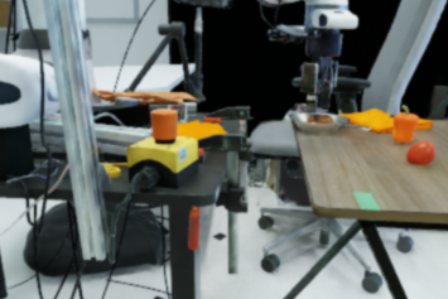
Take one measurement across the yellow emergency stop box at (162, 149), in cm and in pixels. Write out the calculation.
Actual size: about 10.7 cm
Endpoints: (162, 108), (162, 186)
Size in pixels = 186 - 108 = 78 px
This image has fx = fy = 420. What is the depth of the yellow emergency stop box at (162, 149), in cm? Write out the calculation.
Depth = focal length * actual size / size in pixels = 420 * 10.7 / 78 = 57.6 cm
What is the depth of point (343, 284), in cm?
158.0
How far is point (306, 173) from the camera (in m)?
0.661
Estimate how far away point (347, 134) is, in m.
0.926
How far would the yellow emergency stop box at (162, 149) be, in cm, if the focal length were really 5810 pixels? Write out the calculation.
Depth = focal length * actual size / size in pixels = 5810 * 10.7 / 78 = 797.0 cm
